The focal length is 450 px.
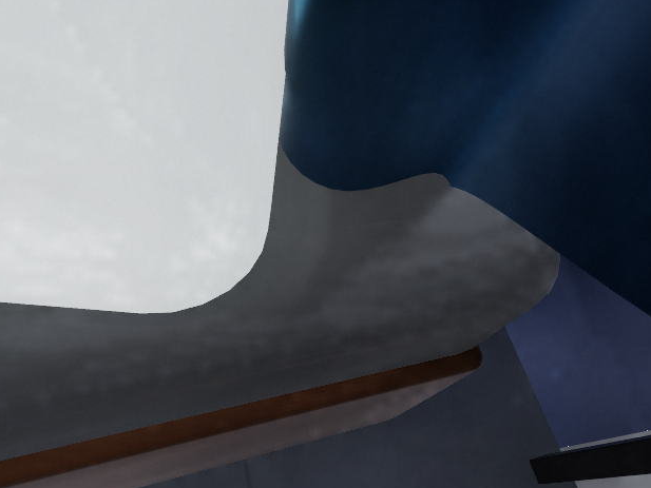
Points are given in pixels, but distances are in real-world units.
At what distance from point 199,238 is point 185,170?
29 millimetres

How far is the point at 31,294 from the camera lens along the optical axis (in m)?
0.183

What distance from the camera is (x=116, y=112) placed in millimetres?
182

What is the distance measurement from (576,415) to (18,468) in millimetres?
795

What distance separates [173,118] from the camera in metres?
0.194

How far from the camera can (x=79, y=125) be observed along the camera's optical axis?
180mm

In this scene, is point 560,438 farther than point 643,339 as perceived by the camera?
Yes

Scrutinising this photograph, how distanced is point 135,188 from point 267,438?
41.2 centimetres

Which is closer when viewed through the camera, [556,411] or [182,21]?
[182,21]

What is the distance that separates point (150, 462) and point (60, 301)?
1.003 feet

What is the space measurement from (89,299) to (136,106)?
81 millimetres

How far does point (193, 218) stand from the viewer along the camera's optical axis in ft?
0.589

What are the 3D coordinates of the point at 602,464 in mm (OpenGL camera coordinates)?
(399, -317, -632)

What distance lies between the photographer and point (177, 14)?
225mm

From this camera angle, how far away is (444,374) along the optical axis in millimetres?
450

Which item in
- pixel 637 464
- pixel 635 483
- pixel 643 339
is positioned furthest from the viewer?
pixel 635 483

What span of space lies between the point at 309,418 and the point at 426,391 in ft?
0.474

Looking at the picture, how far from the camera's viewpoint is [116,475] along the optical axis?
0.451m

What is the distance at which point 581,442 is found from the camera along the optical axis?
75.9 cm

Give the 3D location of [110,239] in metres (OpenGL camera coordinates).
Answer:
(-0.081, 0.002, -0.172)

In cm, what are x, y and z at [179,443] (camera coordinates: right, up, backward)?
(-12.2, -16.7, -38.2)

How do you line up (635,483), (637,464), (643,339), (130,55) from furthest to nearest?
(635,483) → (643,339) → (637,464) → (130,55)

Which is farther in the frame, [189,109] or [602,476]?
[602,476]
